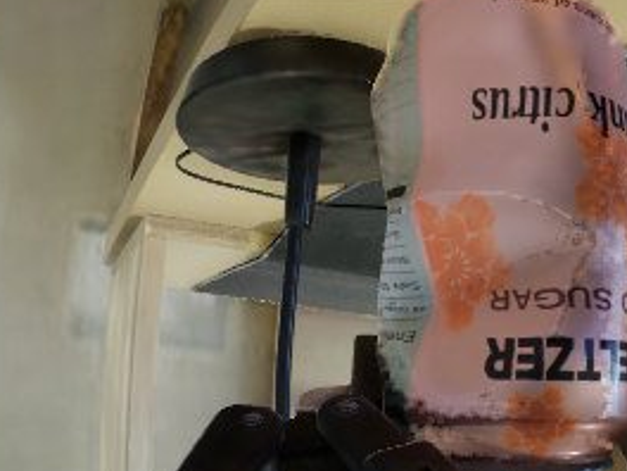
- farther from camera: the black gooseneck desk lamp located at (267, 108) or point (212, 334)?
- Point (212, 334).
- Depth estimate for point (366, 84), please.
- Approximately 0.228m.
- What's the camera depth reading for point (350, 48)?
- Approximately 0.230m.
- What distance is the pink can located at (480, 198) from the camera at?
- Approximately 0.124m.
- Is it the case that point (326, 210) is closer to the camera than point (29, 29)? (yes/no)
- Yes.
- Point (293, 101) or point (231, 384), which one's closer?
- Point (293, 101).
